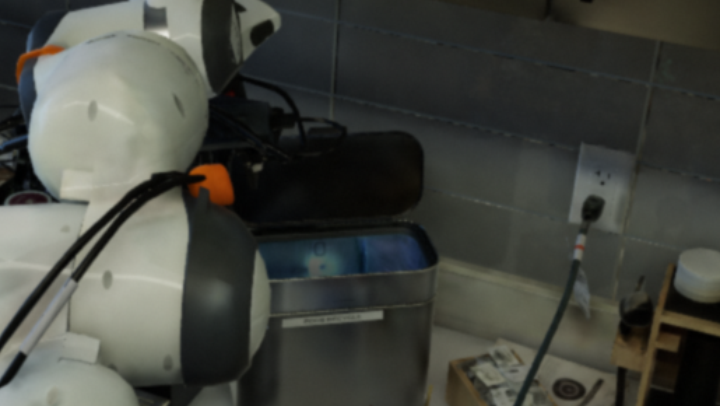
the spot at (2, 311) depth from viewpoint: 0.72 meters
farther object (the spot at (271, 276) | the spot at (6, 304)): the spot at (271, 276)
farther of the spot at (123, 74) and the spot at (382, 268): the spot at (382, 268)
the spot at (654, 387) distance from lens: 1.69 meters
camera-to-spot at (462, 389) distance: 1.58 meters
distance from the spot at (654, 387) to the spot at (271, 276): 0.53 meters
